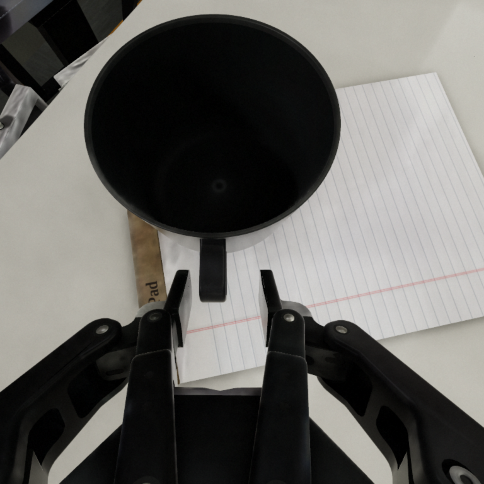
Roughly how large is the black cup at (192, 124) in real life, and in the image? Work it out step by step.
Real span ≈ 13.9 cm
Opposite edges: (110, 57), (296, 209)
Span in the image = √((296 - 110)² + (209 - 57)²) = 240 px
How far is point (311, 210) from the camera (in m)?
0.206
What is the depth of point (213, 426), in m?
0.064
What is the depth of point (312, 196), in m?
0.209
